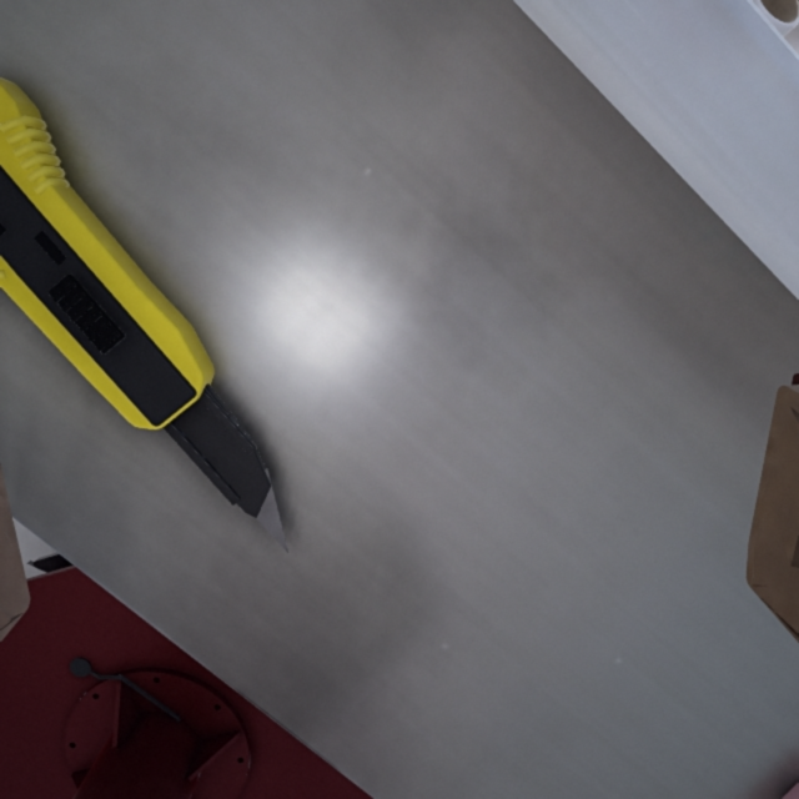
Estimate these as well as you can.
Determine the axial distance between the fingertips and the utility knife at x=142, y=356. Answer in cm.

15.3 cm.

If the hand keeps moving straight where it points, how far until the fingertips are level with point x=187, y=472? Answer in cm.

16.4 cm.

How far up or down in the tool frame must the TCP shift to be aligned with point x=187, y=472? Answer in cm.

7.4 cm down.

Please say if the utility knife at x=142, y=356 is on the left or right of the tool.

Left.

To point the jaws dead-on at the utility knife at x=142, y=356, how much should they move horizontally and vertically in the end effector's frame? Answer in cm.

8.0 cm to the left / 2.7 cm down.

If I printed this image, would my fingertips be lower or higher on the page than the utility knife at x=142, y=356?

Lower.

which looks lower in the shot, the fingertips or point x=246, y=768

Point x=246, y=768.

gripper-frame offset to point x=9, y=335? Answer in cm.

13.3 cm to the left / 2.4 cm down / 17.1 cm forward.

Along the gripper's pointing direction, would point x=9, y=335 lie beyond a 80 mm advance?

Yes.

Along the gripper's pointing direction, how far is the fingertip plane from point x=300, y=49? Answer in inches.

6.9 in.

